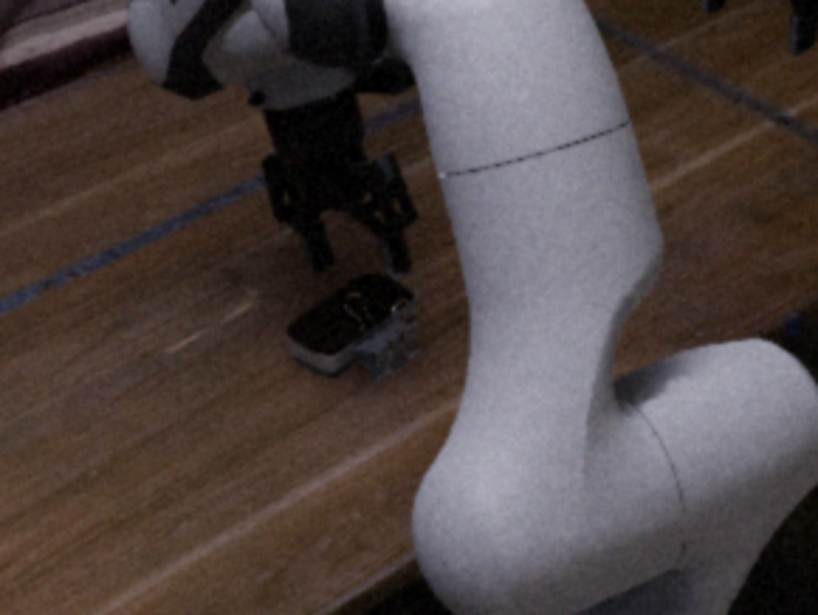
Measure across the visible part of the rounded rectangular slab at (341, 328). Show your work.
True size: about 11.5 cm
Opposite edges: (296, 362), (401, 285)
Apparent size = sqrt((401 - 296)^2 + (362 - 285)^2) = 130 px
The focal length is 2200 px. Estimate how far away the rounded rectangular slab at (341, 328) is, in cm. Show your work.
Depth = focal length * true size / apparent size = 2200 * 11.5 / 130 = 194.6 cm
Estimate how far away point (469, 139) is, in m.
1.166
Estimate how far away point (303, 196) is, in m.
1.787
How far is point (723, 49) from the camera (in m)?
2.299
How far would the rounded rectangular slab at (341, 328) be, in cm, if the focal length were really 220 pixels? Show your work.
Depth = focal length * true size / apparent size = 220 * 11.5 / 130 = 19.5 cm
